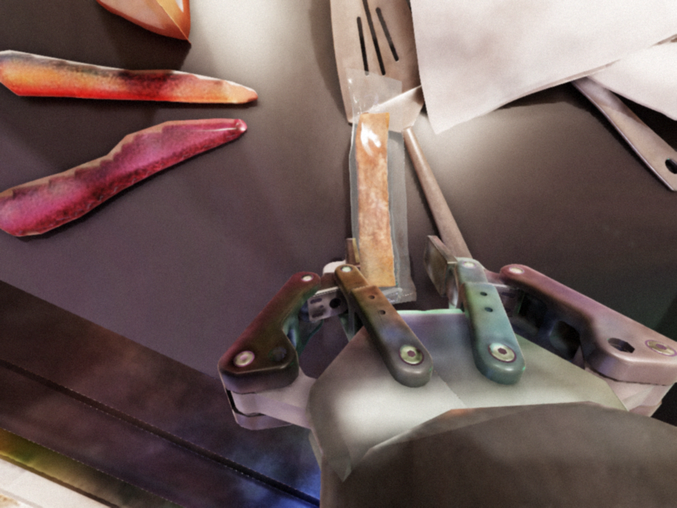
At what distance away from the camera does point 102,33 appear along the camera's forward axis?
17.9cm

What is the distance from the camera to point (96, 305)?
193 millimetres

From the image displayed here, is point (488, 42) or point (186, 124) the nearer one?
point (488, 42)

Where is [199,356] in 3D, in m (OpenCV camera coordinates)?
(-0.104, 0.077, 0.196)

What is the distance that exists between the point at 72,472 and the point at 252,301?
76.4cm

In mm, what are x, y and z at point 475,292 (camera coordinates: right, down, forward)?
(51, 14, 98)

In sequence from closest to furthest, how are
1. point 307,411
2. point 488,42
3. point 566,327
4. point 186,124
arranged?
point 307,411, point 566,327, point 488,42, point 186,124

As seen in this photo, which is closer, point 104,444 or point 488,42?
point 488,42

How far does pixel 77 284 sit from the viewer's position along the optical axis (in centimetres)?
19.2

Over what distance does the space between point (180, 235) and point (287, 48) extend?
0.490 ft

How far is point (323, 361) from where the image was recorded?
19.7 centimetres

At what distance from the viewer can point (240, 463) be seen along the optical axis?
1.722 feet

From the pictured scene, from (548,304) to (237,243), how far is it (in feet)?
0.590

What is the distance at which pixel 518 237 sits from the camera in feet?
0.624

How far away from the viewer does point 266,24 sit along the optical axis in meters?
0.179

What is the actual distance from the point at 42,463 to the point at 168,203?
787 millimetres

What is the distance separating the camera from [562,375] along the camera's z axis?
7.2cm
